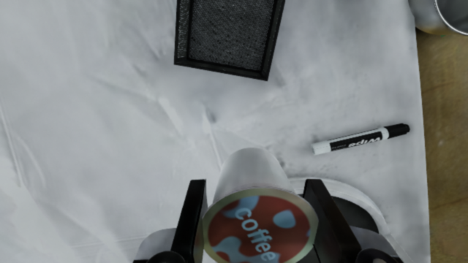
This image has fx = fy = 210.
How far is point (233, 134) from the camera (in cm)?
30.6
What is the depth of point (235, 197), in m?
0.080
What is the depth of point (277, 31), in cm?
20.2
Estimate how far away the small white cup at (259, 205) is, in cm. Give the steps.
Actual span ≈ 3.9 cm
Edges: (210, 205), (310, 205)
Span in pixels = 310 - 210 = 100 px
Distance from the camera = focal length * actual span / span in pixels = 210 * 3.9 / 100 = 8.2 cm
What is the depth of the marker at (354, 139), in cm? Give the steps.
Actual span ≈ 10.3 cm
Edges: (311, 149), (388, 132)
Span in pixels = sqrt((388 - 311)^2 + (149 - 132)^2) = 79 px
Distance from the camera = focal length * actual span / span in pixels = 210 * 10.3 / 79 = 27.4 cm
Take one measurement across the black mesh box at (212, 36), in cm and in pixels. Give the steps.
Actual span ≈ 10.5 cm
Edges: (175, 35), (276, 40)
Span in pixels = sqrt((276 - 175)^2 + (40 - 35)^2) = 101 px
